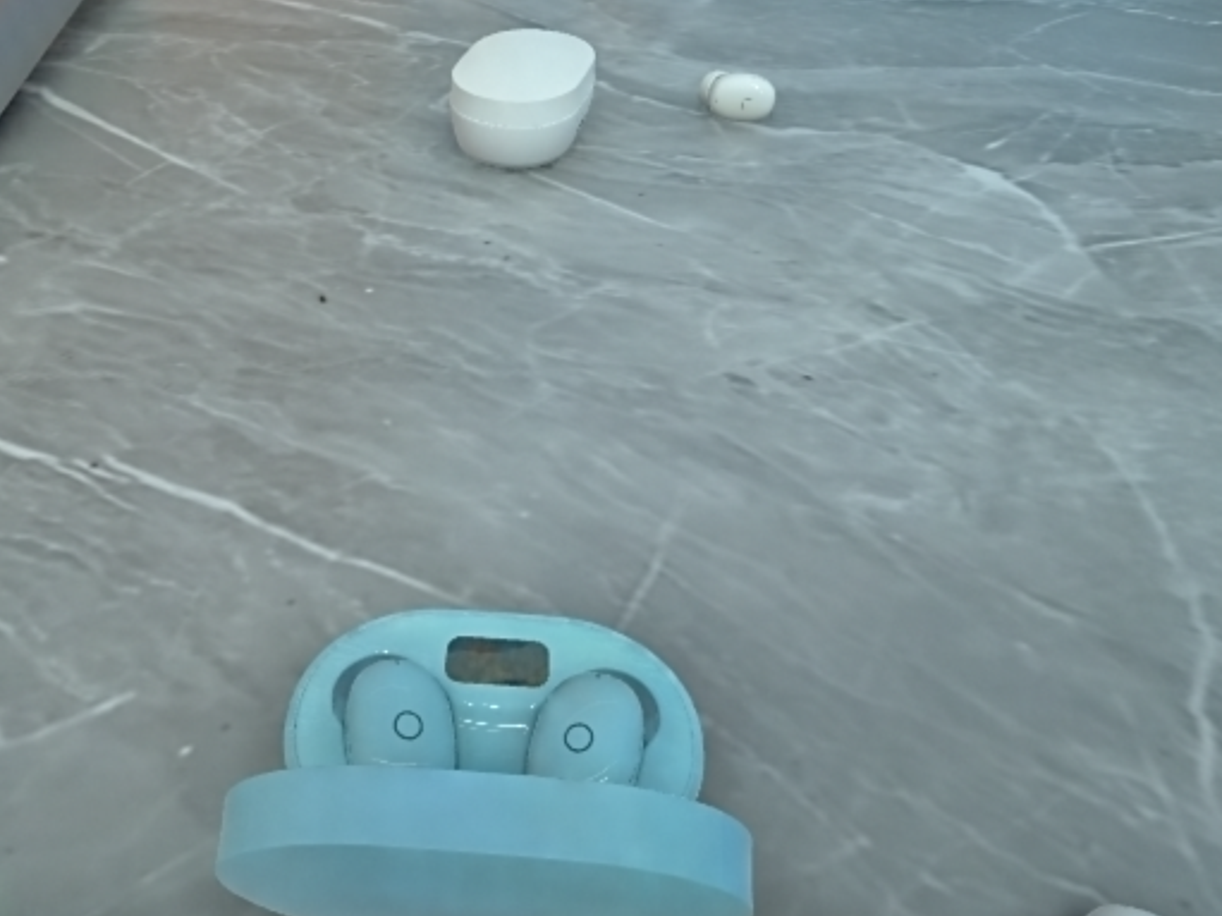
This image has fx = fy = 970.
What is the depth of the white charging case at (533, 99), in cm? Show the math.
True size ≈ 4.3 cm
Edge pixels: (452, 90), (588, 106)
Apparent size = √((588 − 452)² + (106 − 90)²) = 137 px
Depth = focal length × true size / apparent size = 970 × 4.3 / 137 = 30.4 cm
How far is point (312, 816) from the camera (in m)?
0.10
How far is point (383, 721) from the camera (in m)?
0.13
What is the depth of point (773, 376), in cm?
22.8
